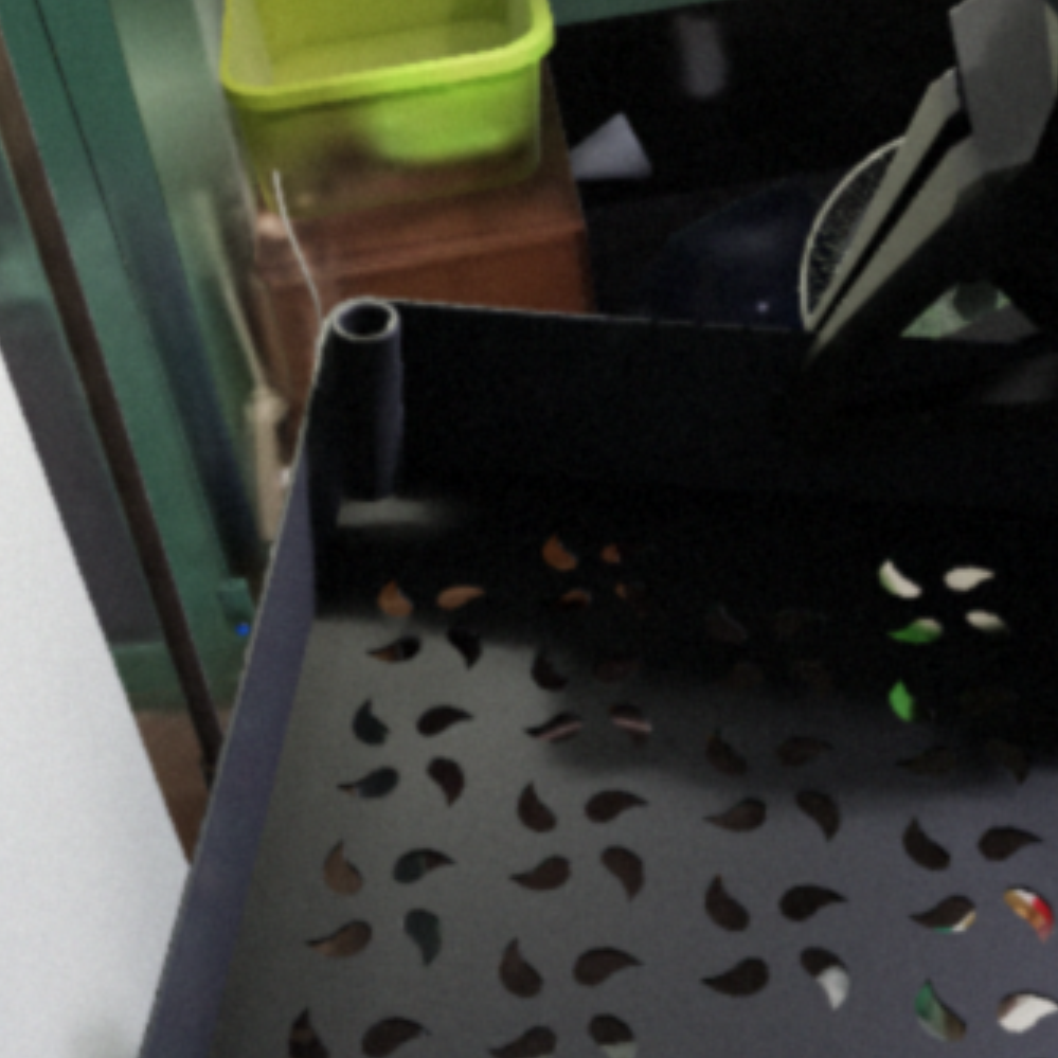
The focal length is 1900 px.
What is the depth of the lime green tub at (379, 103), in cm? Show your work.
Actual span ≈ 36.1 cm
Edges: (219, 78), (552, 22)
Span in pixels = √((552 − 219)² + (78 − 22)²) = 338 px
Depth = focal length × actual span ÷ span in pixels = 1900 × 36.1 ÷ 338 = 202.9 cm
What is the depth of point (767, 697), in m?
0.365
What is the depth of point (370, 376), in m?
0.389
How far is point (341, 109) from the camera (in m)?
2.021
